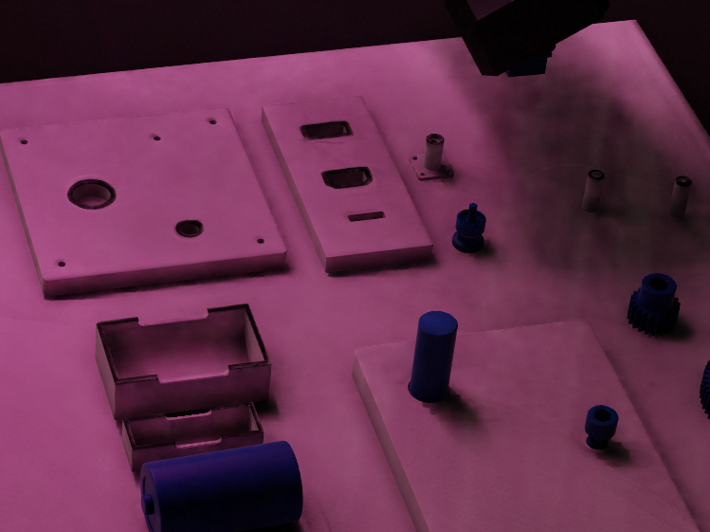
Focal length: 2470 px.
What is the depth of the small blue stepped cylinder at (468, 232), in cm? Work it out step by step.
True size ~ 2.3 cm
Endpoints: (467, 253), (471, 203)
Size in pixels = sqrt((471 - 467)**2 + (253 - 203)**2) = 50 px
Distance from the camera = focal length * true size / size in pixels = 2470 * 2.3 / 50 = 113.6 cm
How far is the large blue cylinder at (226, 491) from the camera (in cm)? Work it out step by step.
True size ~ 6.3 cm
Endpoints: (141, 505), (301, 479)
Size in pixels = sqrt((301 - 141)**2 + (505 - 479)**2) = 162 px
Distance from the camera = focal length * true size / size in pixels = 2470 * 6.3 / 162 = 96.1 cm
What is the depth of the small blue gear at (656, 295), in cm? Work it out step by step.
True size ~ 2.6 cm
Endpoints: (648, 332), (661, 274)
Size in pixels = sqrt((661 - 648)**2 + (332 - 274)**2) = 59 px
Distance from the camera = focal length * true size / size in pixels = 2470 * 2.6 / 59 = 108.8 cm
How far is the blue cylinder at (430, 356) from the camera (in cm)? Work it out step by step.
True size ~ 1.6 cm
Endpoints: (414, 354), (453, 359)
Size in pixels = sqrt((453 - 414)**2 + (359 - 354)**2) = 39 px
Distance from the camera = focal length * true size / size in pixels = 2470 * 1.6 / 39 = 101.3 cm
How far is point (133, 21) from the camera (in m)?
1.25
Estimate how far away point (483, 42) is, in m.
1.05
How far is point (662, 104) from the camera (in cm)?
120.4
